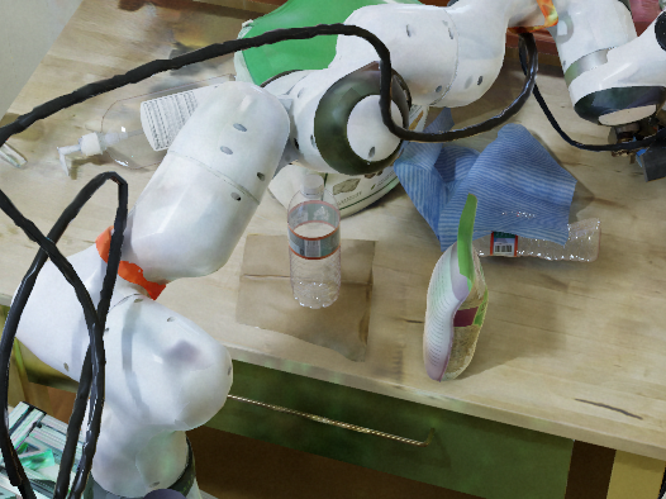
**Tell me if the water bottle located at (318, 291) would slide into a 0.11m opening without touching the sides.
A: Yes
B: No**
A

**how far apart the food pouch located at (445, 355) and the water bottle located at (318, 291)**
0.2m

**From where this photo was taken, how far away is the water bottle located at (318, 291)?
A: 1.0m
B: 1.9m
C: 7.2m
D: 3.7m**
B

